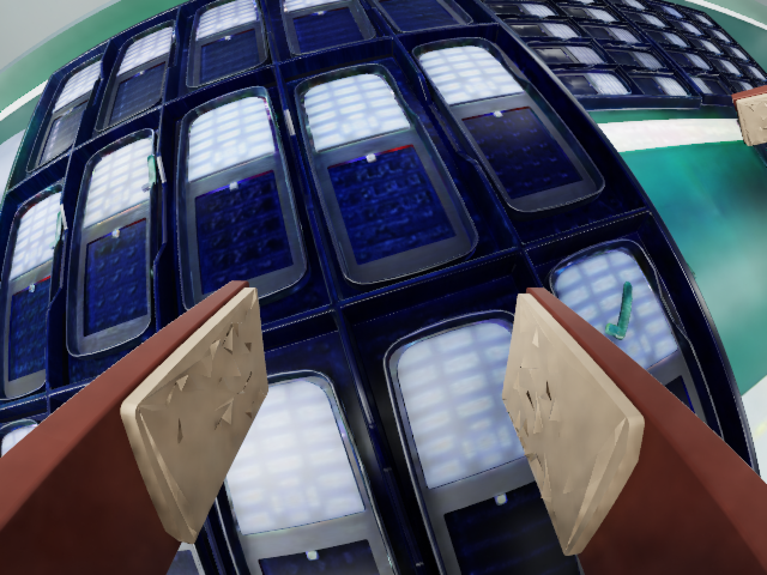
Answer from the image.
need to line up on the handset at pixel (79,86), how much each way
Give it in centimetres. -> left: 24.1; up: 11.8
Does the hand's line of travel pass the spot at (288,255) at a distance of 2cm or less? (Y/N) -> N.
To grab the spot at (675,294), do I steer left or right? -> right
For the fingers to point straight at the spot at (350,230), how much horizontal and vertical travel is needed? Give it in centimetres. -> left: 1.5; up: 0.8
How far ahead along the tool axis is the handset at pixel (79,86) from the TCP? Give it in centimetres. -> 17.4
